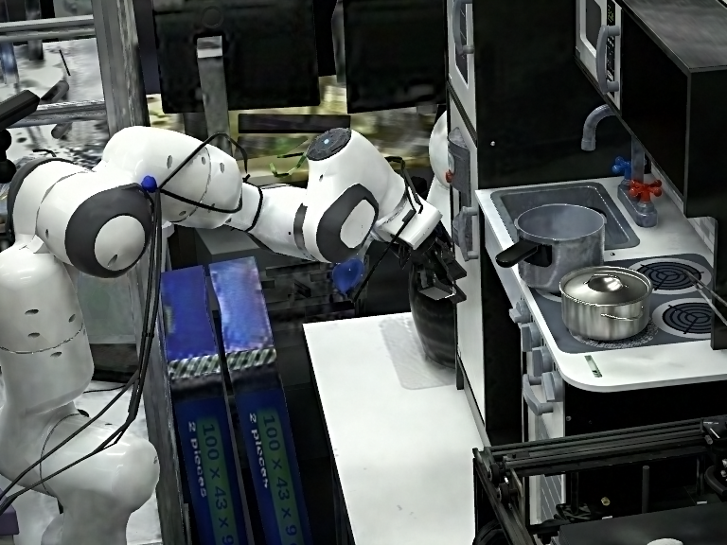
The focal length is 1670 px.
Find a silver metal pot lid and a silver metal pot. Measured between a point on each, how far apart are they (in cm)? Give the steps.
Silver metal pot lid: at (638, 285), depth ≈ 216.8 cm
Silver metal pot: at (576, 313), depth ≈ 213.8 cm
Gap in the image plane ≈ 9.1 cm
Depth gap = 216.8 − 213.8 = 3.0 cm
Straight-line distance = √(gap in the image plane² + depth gap²) = √(9.1² + 3.0²) = 9.6 cm
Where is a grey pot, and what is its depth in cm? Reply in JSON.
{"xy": [573, 234], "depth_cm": 235.1}
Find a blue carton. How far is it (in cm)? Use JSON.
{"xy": [197, 431], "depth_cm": 298.5}
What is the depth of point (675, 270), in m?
2.326
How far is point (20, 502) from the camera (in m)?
3.085
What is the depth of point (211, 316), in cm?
325.6
